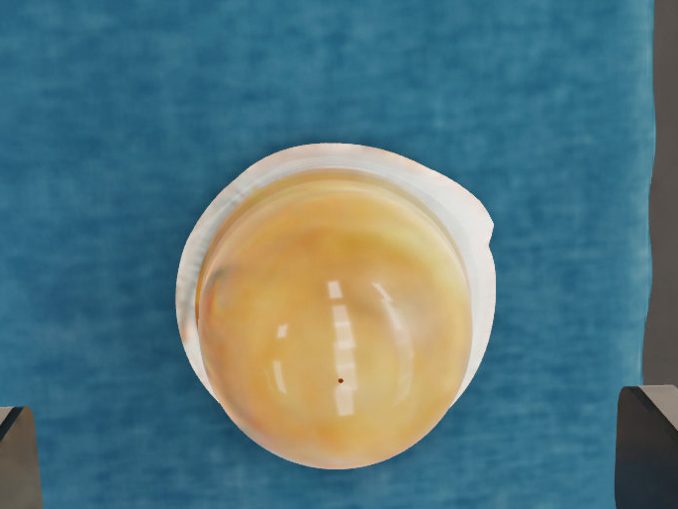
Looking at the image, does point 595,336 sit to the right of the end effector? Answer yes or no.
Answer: yes
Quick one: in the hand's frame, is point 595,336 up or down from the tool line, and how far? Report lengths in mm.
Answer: down by 28 mm
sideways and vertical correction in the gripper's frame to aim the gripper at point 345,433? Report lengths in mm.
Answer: right by 6 mm, then down by 31 mm
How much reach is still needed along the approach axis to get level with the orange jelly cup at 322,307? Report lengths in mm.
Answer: 72 mm
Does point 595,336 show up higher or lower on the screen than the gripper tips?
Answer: higher
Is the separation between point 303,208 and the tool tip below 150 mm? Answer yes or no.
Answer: yes
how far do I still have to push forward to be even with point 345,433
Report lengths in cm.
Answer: 7.0 cm
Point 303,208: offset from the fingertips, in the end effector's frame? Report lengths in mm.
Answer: left by 3 mm, then up by 16 mm, then forward by 97 mm
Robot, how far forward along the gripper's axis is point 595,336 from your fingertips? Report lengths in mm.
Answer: 128 mm
